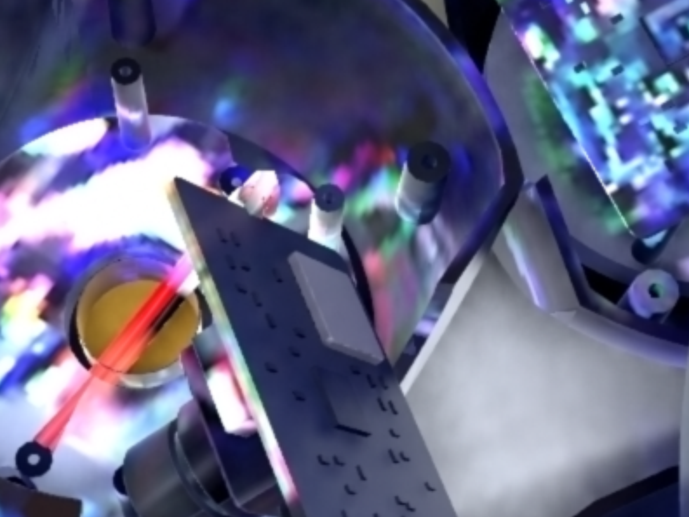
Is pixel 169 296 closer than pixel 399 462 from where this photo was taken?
No

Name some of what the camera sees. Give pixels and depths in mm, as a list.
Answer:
- circuit board (280, 310): 193 mm

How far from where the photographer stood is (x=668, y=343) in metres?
0.20

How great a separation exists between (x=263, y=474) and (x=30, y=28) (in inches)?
3.39

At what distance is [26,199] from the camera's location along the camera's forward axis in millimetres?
238

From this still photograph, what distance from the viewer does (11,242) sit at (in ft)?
0.77

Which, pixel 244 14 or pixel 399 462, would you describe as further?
pixel 244 14

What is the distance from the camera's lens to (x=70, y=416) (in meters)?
0.23

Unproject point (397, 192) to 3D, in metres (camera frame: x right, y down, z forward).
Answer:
(0.007, -0.009, 0.230)

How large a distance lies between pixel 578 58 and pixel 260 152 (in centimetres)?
5.2

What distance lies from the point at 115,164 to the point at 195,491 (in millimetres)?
64

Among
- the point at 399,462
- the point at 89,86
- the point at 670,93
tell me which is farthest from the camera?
the point at 89,86

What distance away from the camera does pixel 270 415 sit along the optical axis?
17.5 centimetres

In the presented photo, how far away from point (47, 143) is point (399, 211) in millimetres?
53

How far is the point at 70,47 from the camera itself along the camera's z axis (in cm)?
24.2

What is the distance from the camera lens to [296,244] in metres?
0.21

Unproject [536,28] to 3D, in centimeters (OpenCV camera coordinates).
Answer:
(2.7, -3.2, 22.8)

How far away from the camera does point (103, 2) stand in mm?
238
